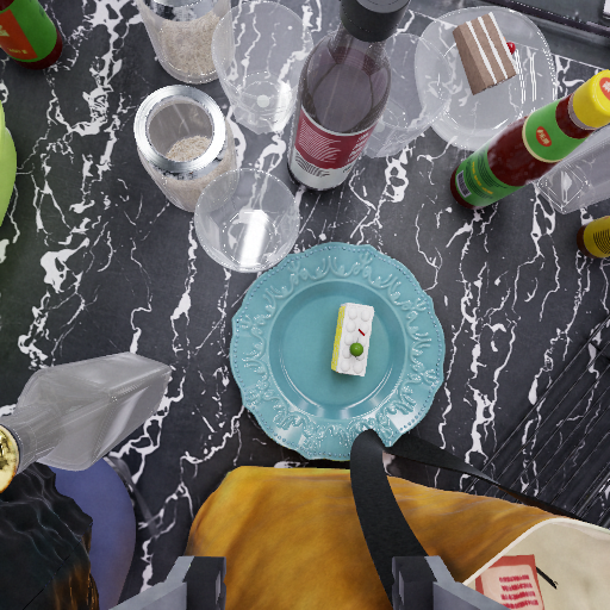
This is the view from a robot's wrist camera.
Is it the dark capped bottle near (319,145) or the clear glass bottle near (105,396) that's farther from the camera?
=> dark capped bottle
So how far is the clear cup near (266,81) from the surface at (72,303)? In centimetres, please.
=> 28.8
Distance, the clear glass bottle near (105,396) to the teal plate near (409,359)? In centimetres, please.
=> 28.6
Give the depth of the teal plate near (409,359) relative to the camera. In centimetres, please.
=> 44.8
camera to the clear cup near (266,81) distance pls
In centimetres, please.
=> 45.3
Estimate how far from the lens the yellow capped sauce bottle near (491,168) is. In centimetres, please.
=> 39.3
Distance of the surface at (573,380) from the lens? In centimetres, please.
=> 47.9
